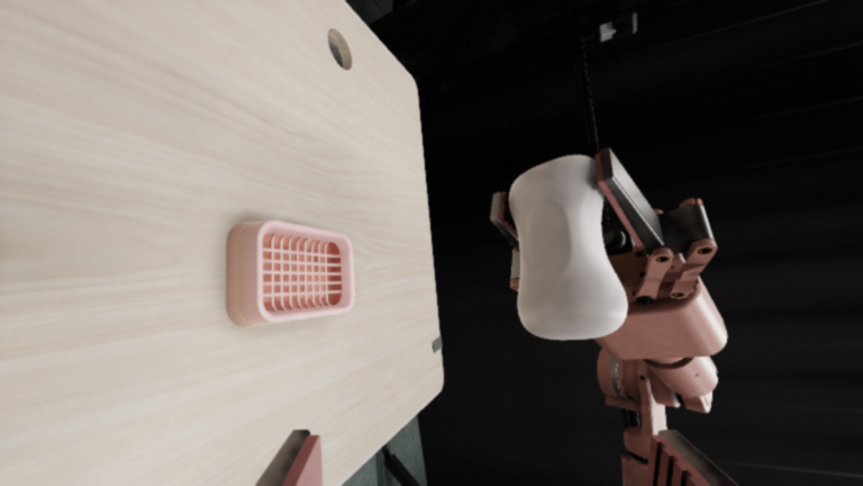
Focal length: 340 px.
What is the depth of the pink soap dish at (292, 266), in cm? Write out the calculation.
Real size ≈ 12.3 cm
Edge pixels: (226, 273), (353, 273)
Apparent size = 353 − 226 = 127 px
Depth = focal length × real size / apparent size = 340 × 12.3 / 127 = 32.9 cm
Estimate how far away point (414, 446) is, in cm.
172.5
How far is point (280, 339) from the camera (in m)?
0.304
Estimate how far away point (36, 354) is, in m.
0.169
